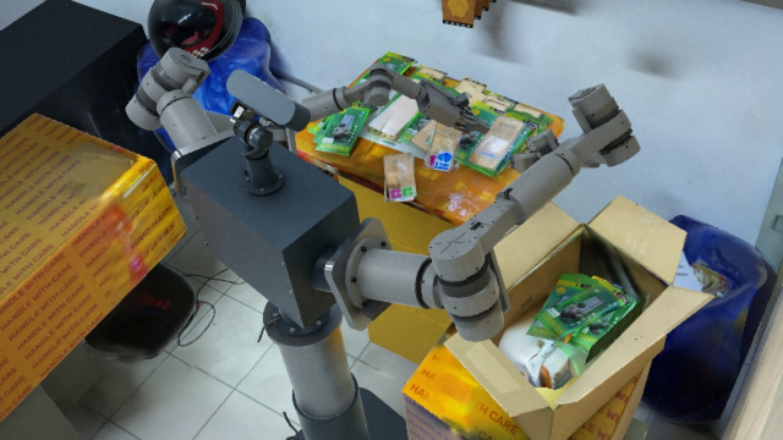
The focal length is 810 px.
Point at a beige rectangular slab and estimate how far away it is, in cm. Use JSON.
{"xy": [499, 136], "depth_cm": 205.2}
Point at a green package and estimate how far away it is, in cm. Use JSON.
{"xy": [604, 301], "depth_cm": 175.2}
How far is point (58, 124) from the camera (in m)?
2.60
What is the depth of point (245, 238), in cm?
133.8
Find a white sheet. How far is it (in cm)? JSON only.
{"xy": [392, 113], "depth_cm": 218.7}
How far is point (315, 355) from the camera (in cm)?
162.6
